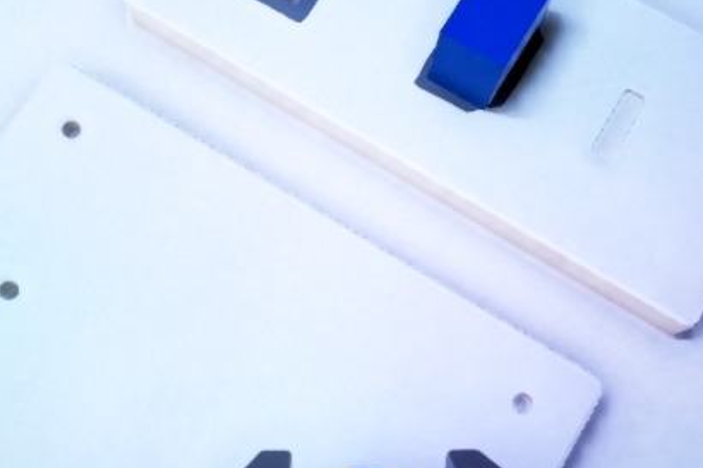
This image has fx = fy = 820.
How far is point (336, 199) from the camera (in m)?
0.15
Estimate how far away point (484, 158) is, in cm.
14.2
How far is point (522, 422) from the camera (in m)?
0.13
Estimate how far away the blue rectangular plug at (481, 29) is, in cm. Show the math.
Actual span ≈ 1.3 cm
Edges: (452, 11), (519, 53)
Span in the image = √((519 − 452)² + (53 − 11)²) = 79 px
Distance from the camera = focal length × actual span / span in the image = 820 × 1.3 / 79 = 13.5 cm
